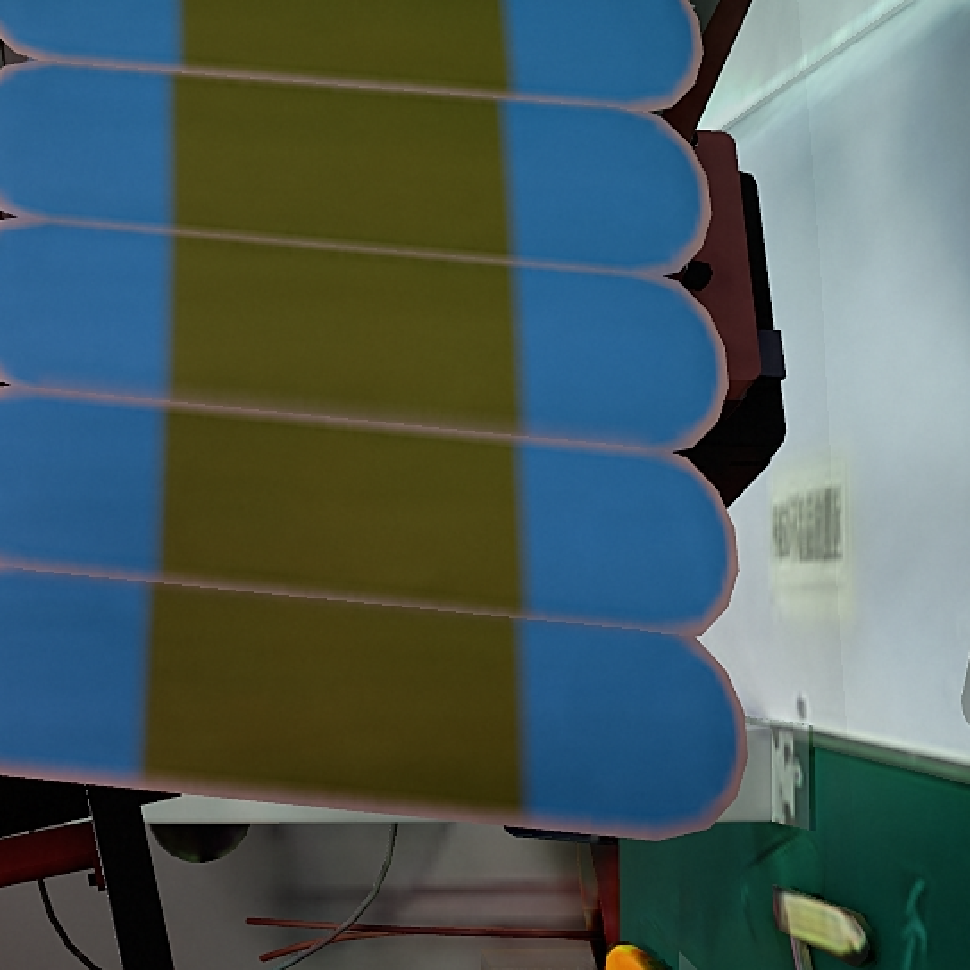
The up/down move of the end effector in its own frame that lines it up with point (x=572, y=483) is 17 mm down.
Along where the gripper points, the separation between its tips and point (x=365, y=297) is 57 mm.
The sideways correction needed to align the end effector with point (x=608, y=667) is 26 mm to the right.
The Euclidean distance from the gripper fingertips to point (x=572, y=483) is 56 mm.
